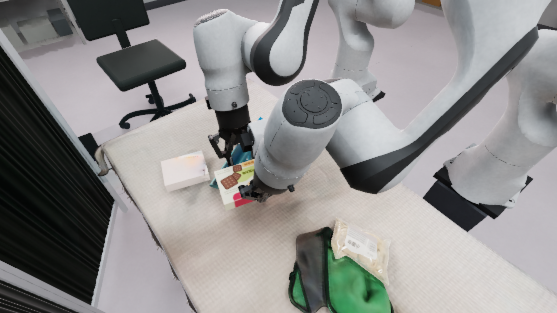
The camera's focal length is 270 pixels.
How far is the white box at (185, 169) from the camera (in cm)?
73.6
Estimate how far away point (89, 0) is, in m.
1.558
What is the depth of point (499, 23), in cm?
26.2
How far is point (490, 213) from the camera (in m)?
0.682
